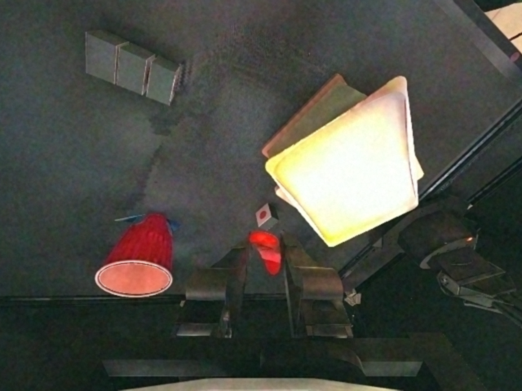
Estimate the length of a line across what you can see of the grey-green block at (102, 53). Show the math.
Physical size ≈ 4.5 cm
Opposite edges: (95, 76), (109, 32)
Size in pixels = sqrt((109 - 95)^2 + (76 - 32)^2) = 46 px
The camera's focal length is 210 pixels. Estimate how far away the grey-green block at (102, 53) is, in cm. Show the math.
Depth = focal length * physical size / size in pixels = 210 * 4.5 / 46 = 20.5 cm
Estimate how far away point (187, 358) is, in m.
0.076
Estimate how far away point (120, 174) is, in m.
0.308
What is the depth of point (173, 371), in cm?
7.8
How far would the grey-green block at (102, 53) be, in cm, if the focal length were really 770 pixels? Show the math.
Depth = focal length * physical size / size in pixels = 770 * 4.5 / 46 = 75.3 cm
